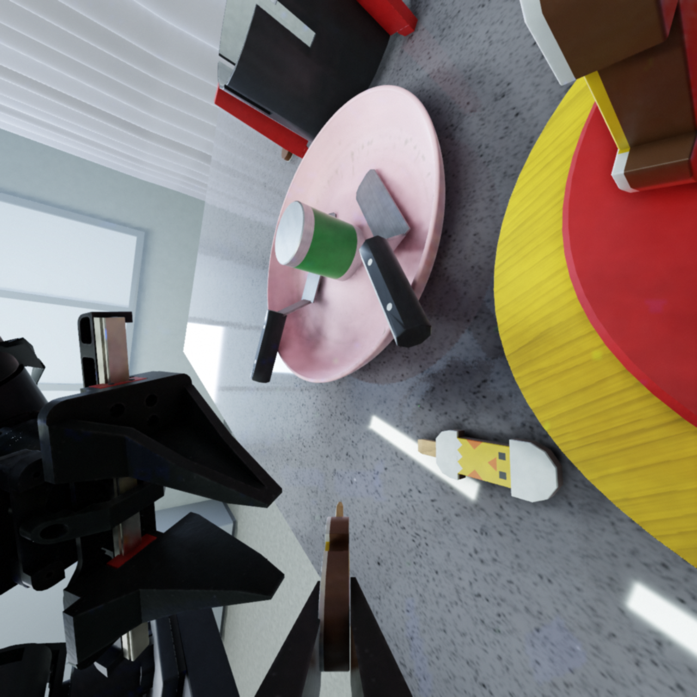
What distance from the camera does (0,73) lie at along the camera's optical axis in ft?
3.349

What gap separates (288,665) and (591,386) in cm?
10.2

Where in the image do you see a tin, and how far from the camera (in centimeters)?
(328, 243), 22.4 centimeters

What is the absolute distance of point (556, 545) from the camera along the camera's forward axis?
0.132m

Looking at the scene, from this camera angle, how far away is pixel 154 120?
1.157m

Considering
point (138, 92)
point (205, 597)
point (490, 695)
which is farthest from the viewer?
point (138, 92)

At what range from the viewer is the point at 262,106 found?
0.279m

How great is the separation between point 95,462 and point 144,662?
306mm

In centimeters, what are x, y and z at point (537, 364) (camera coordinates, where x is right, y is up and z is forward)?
(6.1, -0.5, 9.6)

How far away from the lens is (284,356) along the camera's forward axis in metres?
0.290

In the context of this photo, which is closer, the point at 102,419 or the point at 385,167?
the point at 102,419

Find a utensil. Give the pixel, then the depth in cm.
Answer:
(407, 305), 14.7 cm

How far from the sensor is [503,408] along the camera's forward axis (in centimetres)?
15.5

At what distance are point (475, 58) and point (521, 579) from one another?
296 mm

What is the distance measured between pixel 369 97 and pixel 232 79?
12.4 cm

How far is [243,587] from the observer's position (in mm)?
117

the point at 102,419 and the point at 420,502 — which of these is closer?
the point at 102,419

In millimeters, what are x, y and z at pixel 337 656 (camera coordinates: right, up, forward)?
(-3, -77, 75)

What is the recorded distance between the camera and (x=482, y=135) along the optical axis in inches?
7.06
